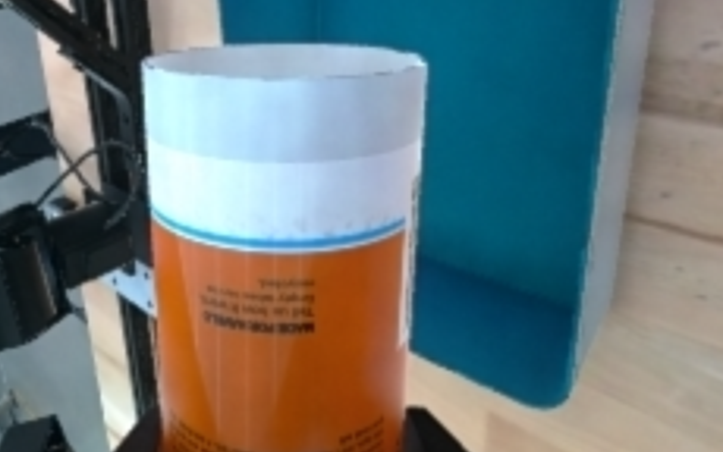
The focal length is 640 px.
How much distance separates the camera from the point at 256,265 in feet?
0.31

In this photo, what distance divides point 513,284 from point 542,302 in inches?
0.64

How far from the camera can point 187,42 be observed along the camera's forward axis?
42.7cm

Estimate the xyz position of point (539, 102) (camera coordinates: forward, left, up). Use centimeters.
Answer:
(30.0, -7.5, 5.7)

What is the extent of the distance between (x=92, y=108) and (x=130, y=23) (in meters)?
0.10

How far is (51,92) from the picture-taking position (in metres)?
0.57

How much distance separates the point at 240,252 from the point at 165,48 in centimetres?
39.5

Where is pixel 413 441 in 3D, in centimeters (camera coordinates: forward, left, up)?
(13.5, -0.8, -4.1)

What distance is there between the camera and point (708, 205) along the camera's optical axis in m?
0.28

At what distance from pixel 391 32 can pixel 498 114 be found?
2.68 inches

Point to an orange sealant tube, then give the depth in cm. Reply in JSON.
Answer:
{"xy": [231, 167], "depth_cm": 9.0}

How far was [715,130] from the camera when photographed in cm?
27.0

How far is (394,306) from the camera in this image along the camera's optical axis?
0.11 m

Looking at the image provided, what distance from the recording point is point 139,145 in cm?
47.2

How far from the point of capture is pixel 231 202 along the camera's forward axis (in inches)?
3.64
